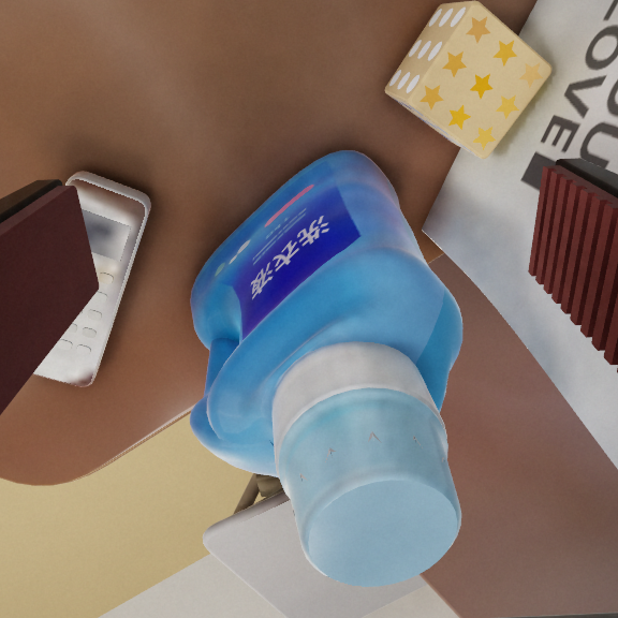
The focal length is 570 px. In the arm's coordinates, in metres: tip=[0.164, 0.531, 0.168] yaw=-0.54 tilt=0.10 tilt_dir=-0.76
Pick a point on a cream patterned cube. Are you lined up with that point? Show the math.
Cream patterned cube: at (466, 42)
Going straight down, the gripper lands at: (270, 82)
Gap right in the picture ≈ 0.097 m
Gap up in the picture ≈ 0.020 m
Picture right, in the arm's axes = (cos(yaw), sin(yaw)) = (cos(-0.54), sin(-0.54)) = (0.858, -0.514)
Picture up, in the arm's axes = (-sin(yaw), cos(yaw)) = (0.514, 0.858)
Move = gap right · picture right + gap up · picture up = 0.097 · (0.858, -0.514) + 0.020 · (0.514, 0.858) = (0.094, -0.033) m
New position = tip + move = (0.164, 0.531) + (0.094, -0.033) = (0.258, 0.498) m
Length of the move = √(0.094² + (-0.033)²) = 0.100 m
Lined up (within 0.02 m)? 0.100 ≥ 0.02, so no
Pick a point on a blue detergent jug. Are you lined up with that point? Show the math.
Blue detergent jug: at (332, 309)
Going straight down, the gripper lands at: (270, 82)
Gap right in the picture ≈ 0.012 m
Gap up in the picture ≈ -0.064 m
Picture right, in the arm's axes = (cos(yaw), sin(yaw)) = (cos(-0.54), sin(-0.54)) = (0.858, -0.514)
Picture up, in the arm's axes = (-sin(yaw), cos(yaw)) = (0.514, 0.858)
Move = gap right · picture right + gap up · picture up = 0.012 · (0.858, -0.514) + (-0.064) · (0.514, 0.858) = (-0.023, -0.061) m
New position = tip + move = (0.164, 0.531) + (-0.023, -0.061) = (0.141, 0.470) m
Length of the move = √((-0.023)² + (-0.061)²) = 0.065 m
Lined up (within 0.02 m)? 0.065 ≥ 0.02, so no
